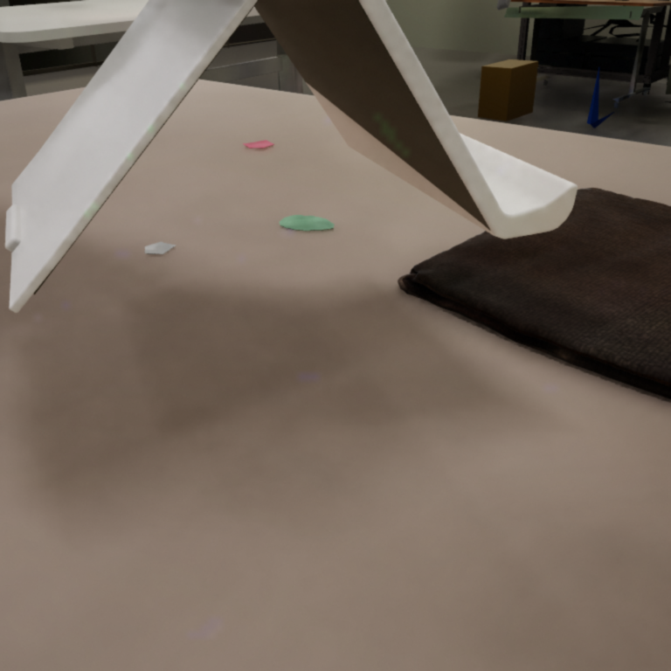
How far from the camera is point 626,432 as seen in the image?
0.738 feet

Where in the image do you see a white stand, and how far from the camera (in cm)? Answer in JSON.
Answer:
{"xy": [360, 58], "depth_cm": 18.7}

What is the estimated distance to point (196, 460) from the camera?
0.215 m

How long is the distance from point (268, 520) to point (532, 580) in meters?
0.067

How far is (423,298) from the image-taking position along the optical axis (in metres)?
0.308

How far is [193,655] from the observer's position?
0.156 metres

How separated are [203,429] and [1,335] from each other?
0.109 metres

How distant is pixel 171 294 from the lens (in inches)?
12.51

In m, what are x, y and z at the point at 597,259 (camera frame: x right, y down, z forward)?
(0.113, -0.033, 0.321)

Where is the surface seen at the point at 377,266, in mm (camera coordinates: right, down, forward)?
(20, -32, 343)

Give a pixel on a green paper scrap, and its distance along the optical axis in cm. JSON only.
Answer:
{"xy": [322, 224], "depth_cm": 38.8}

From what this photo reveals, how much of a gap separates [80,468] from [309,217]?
0.712 feet

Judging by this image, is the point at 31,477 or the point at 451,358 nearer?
the point at 31,477

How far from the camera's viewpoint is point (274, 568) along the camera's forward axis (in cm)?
17.8

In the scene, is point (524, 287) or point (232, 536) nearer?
point (232, 536)

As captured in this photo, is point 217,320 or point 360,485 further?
point 217,320

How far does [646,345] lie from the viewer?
0.253 metres

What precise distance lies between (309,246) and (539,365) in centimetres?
14.5

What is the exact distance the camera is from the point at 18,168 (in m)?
0.504
